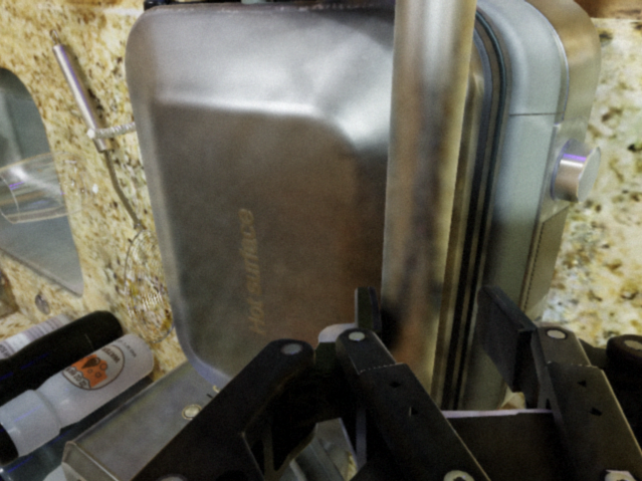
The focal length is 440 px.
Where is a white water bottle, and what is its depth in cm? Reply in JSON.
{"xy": [23, 421], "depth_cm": 55.6}
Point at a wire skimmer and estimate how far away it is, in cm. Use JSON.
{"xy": [92, 114], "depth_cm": 52.4}
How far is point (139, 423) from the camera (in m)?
0.481
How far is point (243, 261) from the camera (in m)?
0.252
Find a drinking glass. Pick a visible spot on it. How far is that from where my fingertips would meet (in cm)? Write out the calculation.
Where the fingertips would meet: pixel (426, 307), depth ≈ 16.9 cm
Drinking glass: pixel (27, 198), depth ≈ 51.8 cm
Forward = object depth − fingertip depth = 51.8 − 16.9 = 34.9 cm
Right of the fingertips ≈ -40.8 cm
Down from the fingertips ≈ -7.6 cm
Distance = √(forward² + right² + down²) = √(34.9² + (-40.8)² + (-7.6)²) = 54.2 cm
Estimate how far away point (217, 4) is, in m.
0.226
